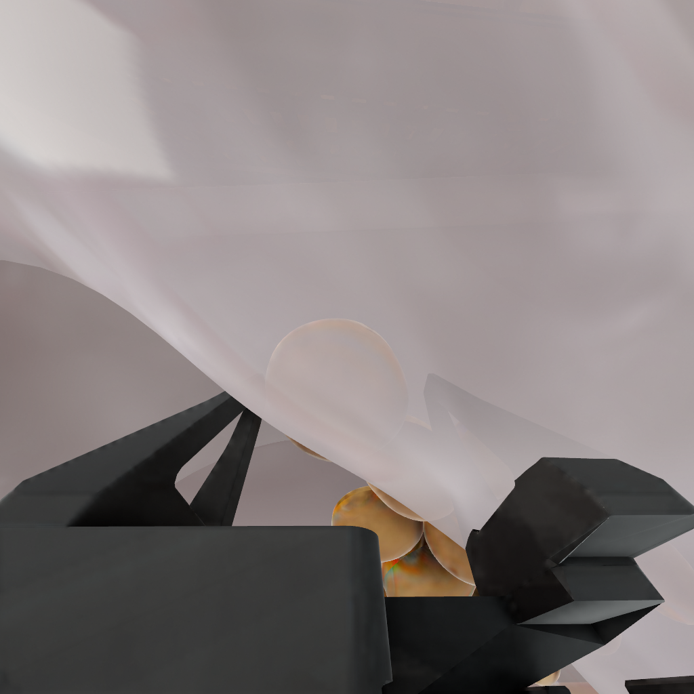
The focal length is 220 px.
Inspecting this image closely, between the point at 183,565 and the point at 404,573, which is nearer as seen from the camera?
the point at 183,565

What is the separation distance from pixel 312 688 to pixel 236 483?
78mm

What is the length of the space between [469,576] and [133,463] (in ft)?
0.57

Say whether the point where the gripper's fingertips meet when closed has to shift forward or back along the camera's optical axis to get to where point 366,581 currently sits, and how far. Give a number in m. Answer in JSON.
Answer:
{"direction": "back", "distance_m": 0.086}

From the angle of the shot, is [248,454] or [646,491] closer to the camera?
[646,491]

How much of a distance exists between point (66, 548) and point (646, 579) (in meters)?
0.11

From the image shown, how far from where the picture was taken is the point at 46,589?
0.106ft

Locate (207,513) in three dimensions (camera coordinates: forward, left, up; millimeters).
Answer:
(82, 51, -61)

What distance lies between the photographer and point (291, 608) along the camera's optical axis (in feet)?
0.10

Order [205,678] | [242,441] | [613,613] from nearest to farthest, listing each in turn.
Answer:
[205,678] < [613,613] < [242,441]

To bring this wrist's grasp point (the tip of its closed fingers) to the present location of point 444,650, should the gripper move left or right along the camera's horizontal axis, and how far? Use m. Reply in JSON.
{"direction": "right", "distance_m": 0.025}

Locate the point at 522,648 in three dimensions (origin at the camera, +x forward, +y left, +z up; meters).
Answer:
(0.058, -0.046, -0.079)

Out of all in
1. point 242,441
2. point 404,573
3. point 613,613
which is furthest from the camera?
point 404,573

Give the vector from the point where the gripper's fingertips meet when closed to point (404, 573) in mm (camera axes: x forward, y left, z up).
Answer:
(38, -41, -141)

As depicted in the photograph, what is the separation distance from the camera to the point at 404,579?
15.5 centimetres

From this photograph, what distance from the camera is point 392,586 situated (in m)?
0.16

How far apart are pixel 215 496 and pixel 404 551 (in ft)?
0.44

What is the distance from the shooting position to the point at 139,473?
4.9 centimetres

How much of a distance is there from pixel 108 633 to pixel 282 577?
2.3 cm

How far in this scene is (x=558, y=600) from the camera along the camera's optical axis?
4.8 centimetres

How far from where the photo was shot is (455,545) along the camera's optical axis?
12.7cm

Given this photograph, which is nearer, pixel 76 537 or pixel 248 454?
pixel 76 537

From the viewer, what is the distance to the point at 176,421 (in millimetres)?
66

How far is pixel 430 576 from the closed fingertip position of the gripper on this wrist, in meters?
0.15

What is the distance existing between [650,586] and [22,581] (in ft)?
0.37

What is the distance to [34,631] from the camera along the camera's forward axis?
0.03 m

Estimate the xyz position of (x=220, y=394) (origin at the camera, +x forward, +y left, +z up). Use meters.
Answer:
(0.085, 0.049, -0.018)
